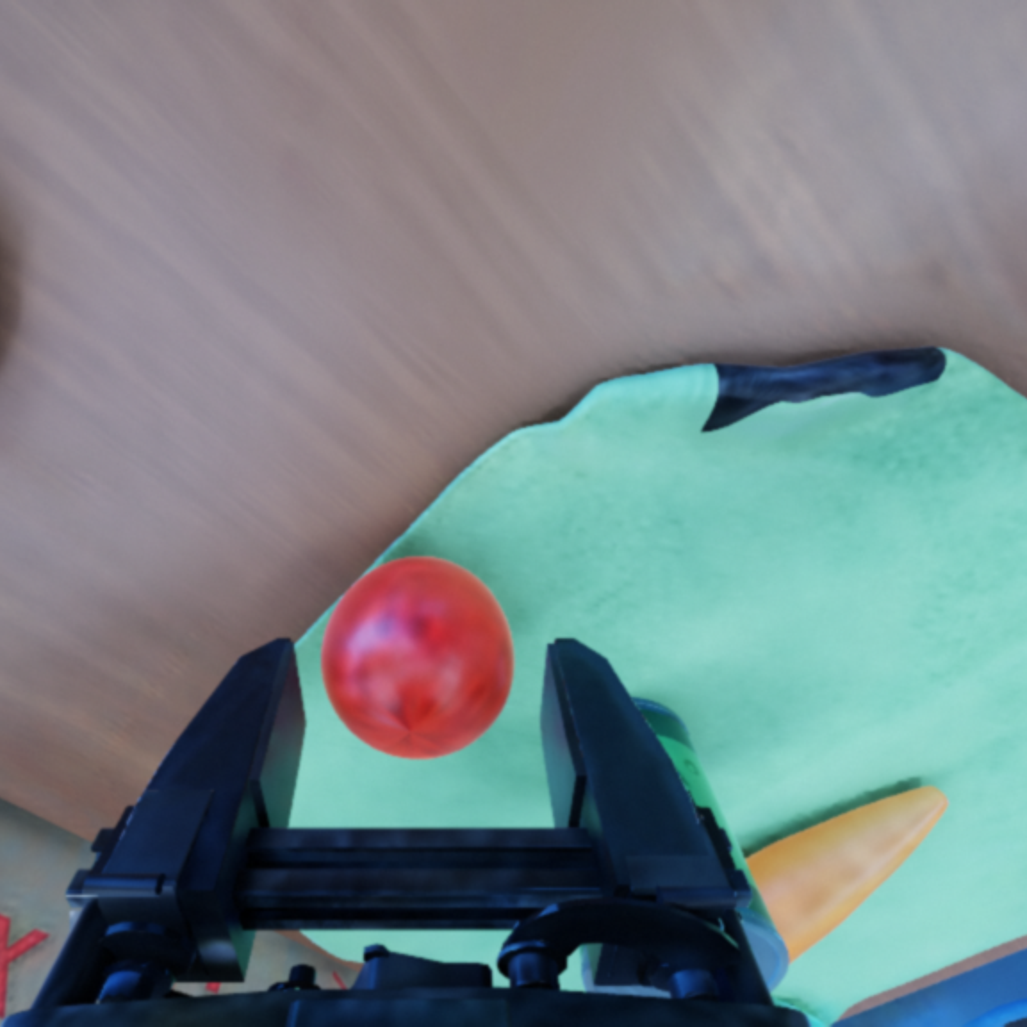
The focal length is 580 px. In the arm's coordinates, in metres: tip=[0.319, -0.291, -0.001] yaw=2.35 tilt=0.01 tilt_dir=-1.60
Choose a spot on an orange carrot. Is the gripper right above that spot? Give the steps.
Orange carrot: pixel (869, 844)
Spot straight below the gripper: (428, 591)
Offset right in the image ≈ 0.136 m
Offset up in the image ≈ -0.085 m
Image right, in the arm's axes = (cos(yaw), sin(yaw)) = (cos(2.35), sin(2.35)) = (-0.703, 0.711)
Image up, in the arm's axes = (-sin(yaw), cos(yaw)) = (-0.711, -0.703)
Move = offset right × image right + offset up × image up = 0.136 × (-0.703, 0.711) + (-0.085) × (-0.711, -0.703) = (-0.035, 0.156) m
Target = tip + move = (0.319, -0.291) + (-0.035, 0.156) = (0.284, -0.135) m
Length of the move = √((-0.035)² + 0.156²) = 0.160 m
Lined up (within 0.02 m)? 0.160 ≥ 0.02, so no
